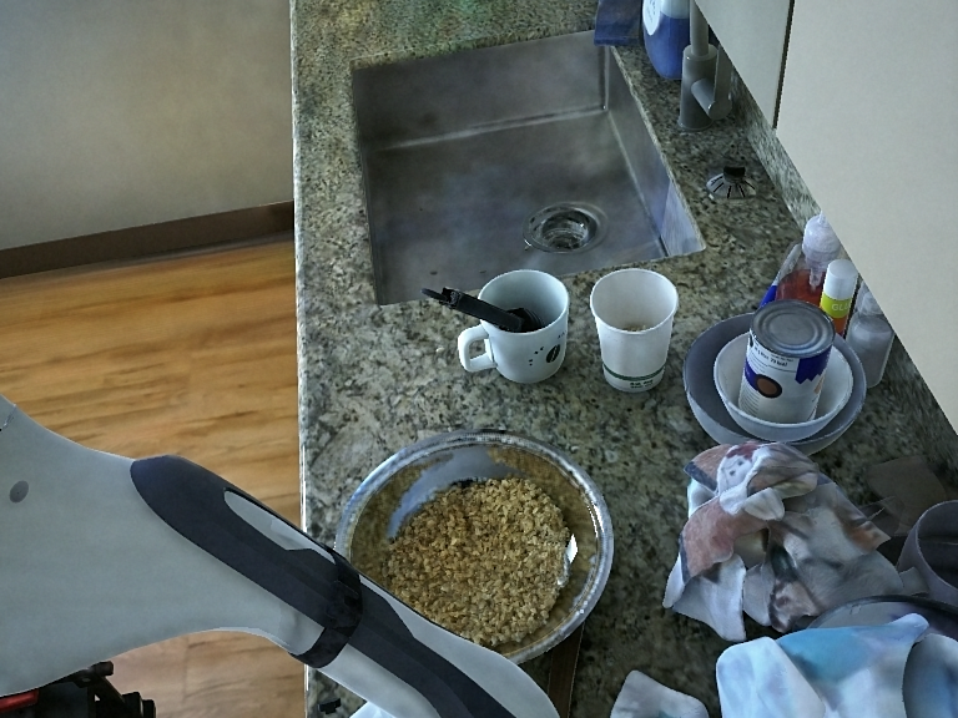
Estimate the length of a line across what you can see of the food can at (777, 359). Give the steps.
Physical span ≈ 7.2 cm
Edge pixels: (746, 354), (826, 367)
Span in pixels = √((826 − 746)² + (367 − 354)²) = 81 px
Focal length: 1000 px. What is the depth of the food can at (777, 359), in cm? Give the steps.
Distance from the camera = focal length × physical span / span in pixels = 1000 × 7.2 / 81 = 88.9 cm
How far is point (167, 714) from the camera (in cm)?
178.1
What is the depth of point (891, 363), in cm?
100.9
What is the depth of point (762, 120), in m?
1.255
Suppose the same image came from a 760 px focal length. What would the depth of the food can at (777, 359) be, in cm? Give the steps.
Distance from the camera = focal length × physical span / span in pixels = 760 × 7.2 / 81 = 67.6 cm
